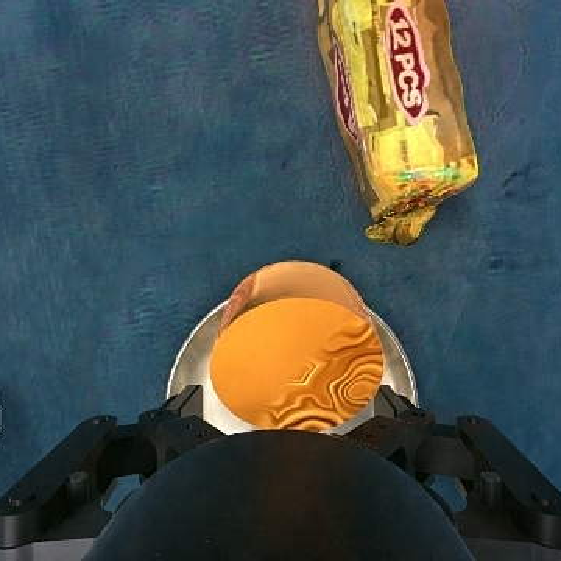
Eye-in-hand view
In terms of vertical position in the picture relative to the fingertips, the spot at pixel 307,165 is further up.
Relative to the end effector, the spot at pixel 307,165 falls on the right.
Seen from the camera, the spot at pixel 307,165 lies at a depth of 21.6 cm.
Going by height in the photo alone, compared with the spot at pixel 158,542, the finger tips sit higher.
